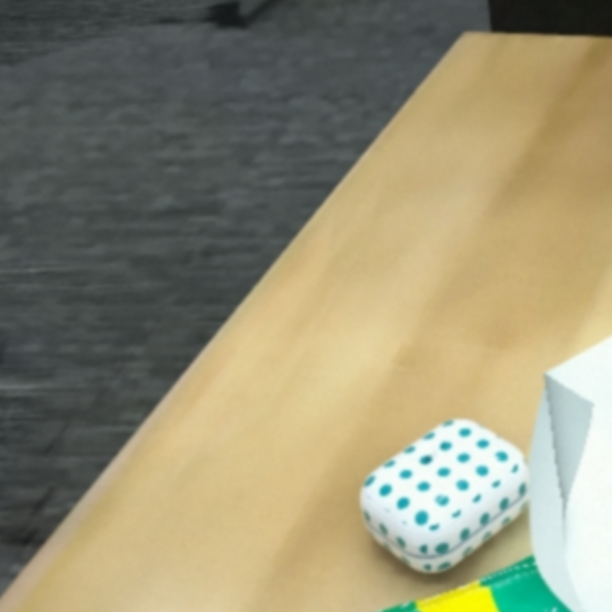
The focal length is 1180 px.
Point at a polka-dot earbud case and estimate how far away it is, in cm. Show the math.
Position in the image: (435, 522)
Edges: (381, 542), (511, 444)
Span in the image = √((511 - 381)² + (542 - 444)²) = 163 px
True span ≈ 6.2 cm
Distance from the camera = focal length · true span / span in the image = 1180 · 6.2 / 163 = 44.9 cm
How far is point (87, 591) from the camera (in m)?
0.46
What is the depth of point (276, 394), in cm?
54.1
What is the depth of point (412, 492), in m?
0.43
